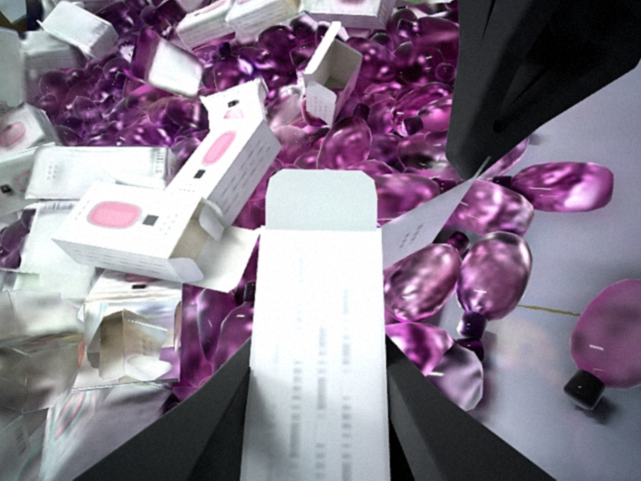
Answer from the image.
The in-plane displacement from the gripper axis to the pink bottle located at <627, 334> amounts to 14.5 centimetres to the right and 5.6 centimetres down.
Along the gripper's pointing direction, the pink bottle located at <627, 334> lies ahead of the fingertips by 6.9 centimetres.
